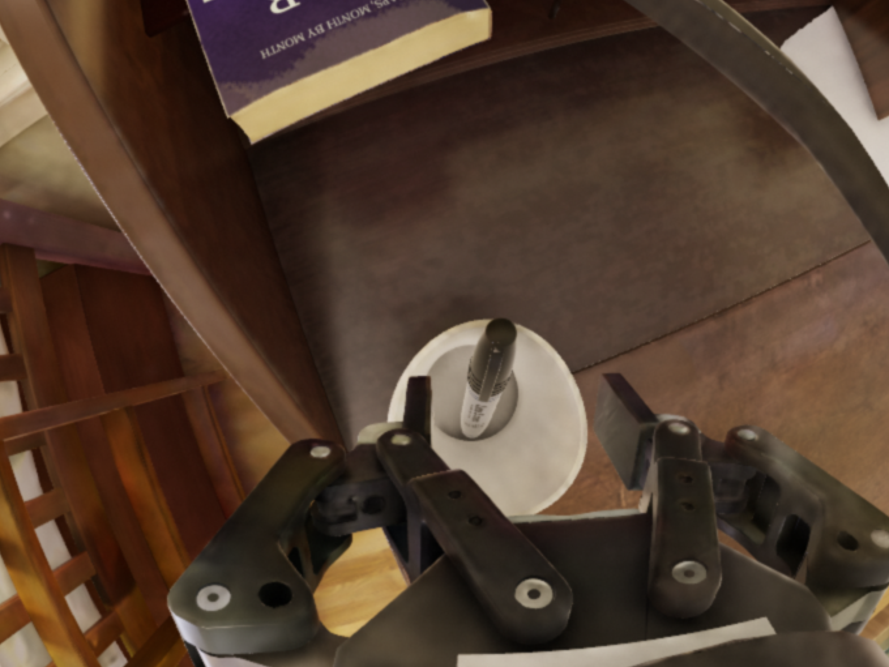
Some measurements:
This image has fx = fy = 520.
the surface at (424, 336) approach depth from the fingertips ... 16.3 centimetres.
the surface at (692, 155) distance (gripper tips) ... 27.4 centimetres.
the surface at (760, 347) along-axis offset from fingertips ... 16.1 centimetres.
TCP lateral offset to the surface at (424, 336) ... Left by 3.1 centimetres.
the surface at (760, 347) sideways distance from gripper ... Right by 21.9 centimetres.
